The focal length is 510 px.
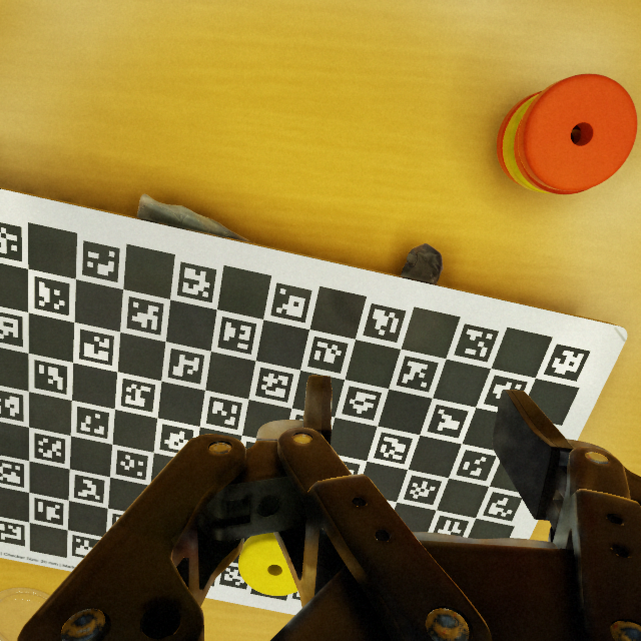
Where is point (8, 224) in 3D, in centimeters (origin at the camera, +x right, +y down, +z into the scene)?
(-12.6, -3.9, 20.6)

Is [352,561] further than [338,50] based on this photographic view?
No

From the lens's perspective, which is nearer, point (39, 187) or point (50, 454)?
point (39, 187)

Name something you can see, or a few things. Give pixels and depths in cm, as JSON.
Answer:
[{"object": "orange disc", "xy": [612, 107], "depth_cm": 17.1}]

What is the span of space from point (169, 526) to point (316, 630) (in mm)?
31

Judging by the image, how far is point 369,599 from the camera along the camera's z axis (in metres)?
0.08

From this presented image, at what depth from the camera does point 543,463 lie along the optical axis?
132 mm

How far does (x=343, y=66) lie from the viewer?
0.20m

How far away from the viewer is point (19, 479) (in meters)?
0.26

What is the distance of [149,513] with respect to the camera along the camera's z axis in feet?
0.30

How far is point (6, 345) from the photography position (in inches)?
8.93

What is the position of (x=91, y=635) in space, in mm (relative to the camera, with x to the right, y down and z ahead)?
(-30, 42, 68)

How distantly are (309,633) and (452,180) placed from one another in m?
0.18

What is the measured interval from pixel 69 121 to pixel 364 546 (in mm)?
209

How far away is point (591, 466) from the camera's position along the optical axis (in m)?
0.12

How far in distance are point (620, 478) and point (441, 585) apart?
0.202 ft

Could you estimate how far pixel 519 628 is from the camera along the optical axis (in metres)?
0.08
